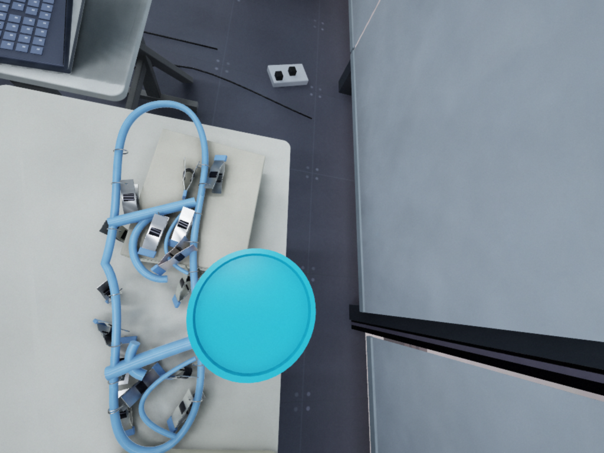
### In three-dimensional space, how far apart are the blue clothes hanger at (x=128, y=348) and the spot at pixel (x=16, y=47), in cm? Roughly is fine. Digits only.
49

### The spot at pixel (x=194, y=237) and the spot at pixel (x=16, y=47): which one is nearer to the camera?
spot at pixel (x=194, y=237)

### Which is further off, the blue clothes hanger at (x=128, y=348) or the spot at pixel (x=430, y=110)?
spot at pixel (x=430, y=110)

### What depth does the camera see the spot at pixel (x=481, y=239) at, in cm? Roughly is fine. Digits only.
53

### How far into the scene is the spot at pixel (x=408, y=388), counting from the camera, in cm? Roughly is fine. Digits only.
69

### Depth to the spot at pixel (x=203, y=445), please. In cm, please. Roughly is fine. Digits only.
30

